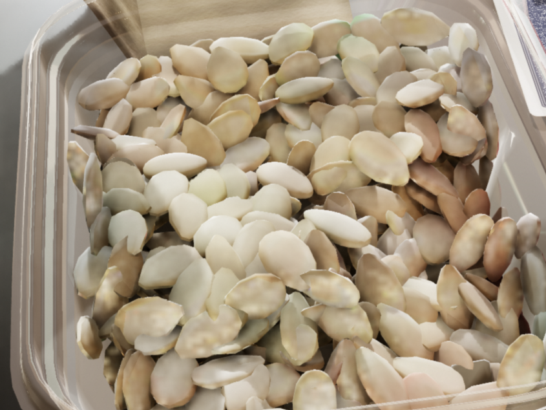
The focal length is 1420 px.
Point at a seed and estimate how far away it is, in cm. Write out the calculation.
Location: (315, 85)
Opposite edges: (275, 96), (333, 84)
Apparent span = √((333 − 275)² + (96 − 84)²) = 59 px
Real span ≈ 1.8 cm
Distance = focal length × real span ÷ apparent span = 1420 × 1.8 ÷ 59 = 43.3 cm
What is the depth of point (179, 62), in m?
0.426
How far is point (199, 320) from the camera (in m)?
0.339
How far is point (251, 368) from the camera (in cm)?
33.4
